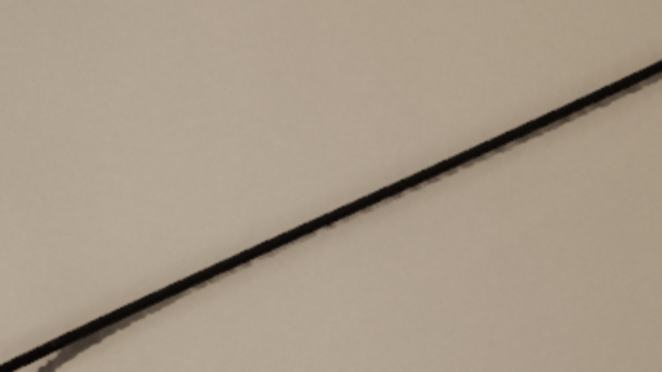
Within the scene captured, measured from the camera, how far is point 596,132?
69.1cm

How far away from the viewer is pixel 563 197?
68.0 centimetres

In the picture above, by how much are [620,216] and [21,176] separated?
21.3 centimetres

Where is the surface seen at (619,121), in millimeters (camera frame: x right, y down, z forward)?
(105, -24, 694)

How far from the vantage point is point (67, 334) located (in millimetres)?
631

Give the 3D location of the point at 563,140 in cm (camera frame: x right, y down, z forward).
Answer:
(8.4, -1.7, 68.8)

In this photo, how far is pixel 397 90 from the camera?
2.263 ft

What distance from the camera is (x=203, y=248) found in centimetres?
65.9

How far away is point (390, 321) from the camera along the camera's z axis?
0.655 meters

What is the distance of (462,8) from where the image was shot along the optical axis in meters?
0.705

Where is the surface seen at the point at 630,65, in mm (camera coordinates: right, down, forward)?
(111, -44, 703)

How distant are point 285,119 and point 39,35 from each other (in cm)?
9.4

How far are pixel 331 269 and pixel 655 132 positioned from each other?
0.433ft

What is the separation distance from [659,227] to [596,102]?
0.051m

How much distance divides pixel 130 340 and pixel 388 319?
89mm

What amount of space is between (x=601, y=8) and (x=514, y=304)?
124 mm

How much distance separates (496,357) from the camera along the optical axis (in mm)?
654

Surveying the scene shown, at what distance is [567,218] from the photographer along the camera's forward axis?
67.7 centimetres
